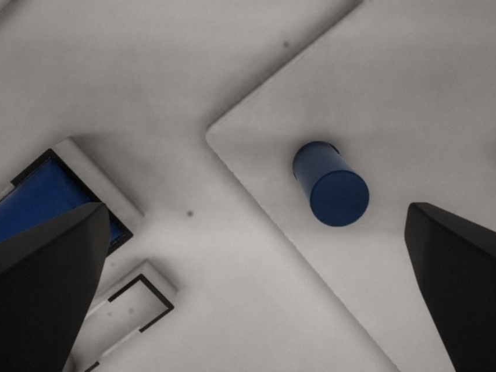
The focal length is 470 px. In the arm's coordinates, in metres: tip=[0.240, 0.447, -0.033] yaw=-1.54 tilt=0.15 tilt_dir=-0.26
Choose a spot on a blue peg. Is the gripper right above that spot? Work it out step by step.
Blue peg: at (325, 188)
Going straight down, the gripper lands at: (251, 176)
Error right in the image: about 0.018 m
Error up in the image: about 0.006 m, after correcting for the viewing angle (in raw pixels, the point is below the landing spot)
Image right, in the arm's axes = (cos(yaw), sin(yaw)) = (cos(-1.54), sin(-1.54)) = (0.031, -1.000)
Image up, in the arm's axes = (-sin(yaw), cos(yaw)) = (1.000, 0.031)
Move = error right * image right + error up * image up = 0.018 * (0.031, -1.000) + 0.006 * (1.000, 0.031) = (0.007, -0.018) m
Goal = tip + move = (0.240, 0.447) + (0.007, -0.018) = (0.247, 0.429) m
Distance to move = sqrt(0.007^2 + (-0.018)^2) = 0.019 m
Lined up (within 0.02 m)? 0.019 < 0.02, so yes
